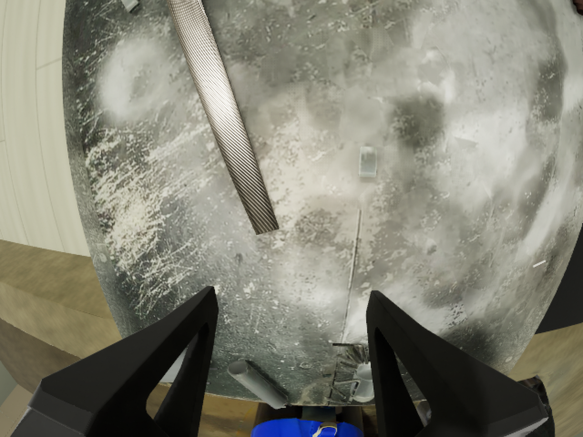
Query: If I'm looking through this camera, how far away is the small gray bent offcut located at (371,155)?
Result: 0.172 metres
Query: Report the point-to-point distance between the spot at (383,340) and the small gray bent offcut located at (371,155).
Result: 0.115 metres
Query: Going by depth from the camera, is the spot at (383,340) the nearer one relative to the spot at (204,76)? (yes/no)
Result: Yes
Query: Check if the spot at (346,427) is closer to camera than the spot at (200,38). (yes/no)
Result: No
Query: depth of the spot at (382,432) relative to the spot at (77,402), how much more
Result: 0.042 metres
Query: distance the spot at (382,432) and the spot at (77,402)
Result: 0.092 metres
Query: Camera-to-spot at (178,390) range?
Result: 0.082 metres
